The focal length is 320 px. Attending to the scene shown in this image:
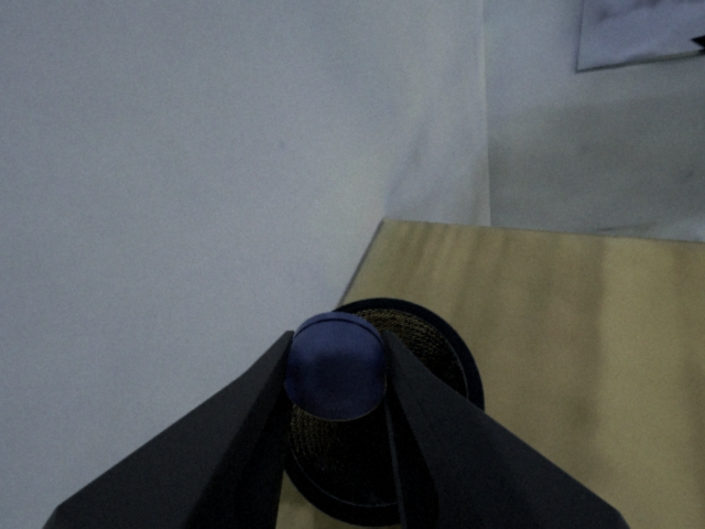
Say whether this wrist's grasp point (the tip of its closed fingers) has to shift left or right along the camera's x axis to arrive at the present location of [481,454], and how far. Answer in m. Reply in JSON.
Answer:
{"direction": "right", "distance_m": 0.026}

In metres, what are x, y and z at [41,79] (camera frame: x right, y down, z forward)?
(-0.110, -0.065, 0.108)

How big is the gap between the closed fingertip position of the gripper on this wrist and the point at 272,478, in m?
0.045

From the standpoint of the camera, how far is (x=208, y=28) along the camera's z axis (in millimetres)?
157

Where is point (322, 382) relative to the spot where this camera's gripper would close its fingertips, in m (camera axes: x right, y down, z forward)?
(-0.004, 0.007, -0.021)

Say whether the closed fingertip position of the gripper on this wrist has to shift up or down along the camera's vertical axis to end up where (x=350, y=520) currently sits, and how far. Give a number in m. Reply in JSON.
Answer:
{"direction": "down", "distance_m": 0.059}

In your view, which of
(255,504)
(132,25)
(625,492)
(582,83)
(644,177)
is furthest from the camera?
(644,177)

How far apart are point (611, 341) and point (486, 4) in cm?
61.6

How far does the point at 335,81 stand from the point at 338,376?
0.236m

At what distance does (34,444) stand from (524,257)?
0.312 meters

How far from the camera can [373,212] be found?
335 mm

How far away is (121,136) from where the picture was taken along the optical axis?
131 millimetres

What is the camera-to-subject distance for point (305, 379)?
95mm

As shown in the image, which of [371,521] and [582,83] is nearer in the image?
[371,521]

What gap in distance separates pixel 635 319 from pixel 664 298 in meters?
0.024

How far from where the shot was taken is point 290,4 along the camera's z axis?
201mm

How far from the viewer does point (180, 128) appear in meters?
0.152

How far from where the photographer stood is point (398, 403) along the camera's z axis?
10.0cm

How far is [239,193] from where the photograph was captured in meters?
0.187

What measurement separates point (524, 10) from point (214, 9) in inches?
24.09

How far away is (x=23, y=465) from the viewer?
118 mm

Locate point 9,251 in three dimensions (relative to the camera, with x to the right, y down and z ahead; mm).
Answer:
(-121, -4, 107)

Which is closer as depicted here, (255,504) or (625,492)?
(255,504)

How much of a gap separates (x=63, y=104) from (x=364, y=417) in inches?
9.17

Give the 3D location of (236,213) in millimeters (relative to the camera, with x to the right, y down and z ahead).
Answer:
(-70, -30, 187)

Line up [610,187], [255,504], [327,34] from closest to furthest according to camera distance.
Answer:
[255,504]
[327,34]
[610,187]

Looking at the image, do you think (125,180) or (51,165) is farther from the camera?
(125,180)
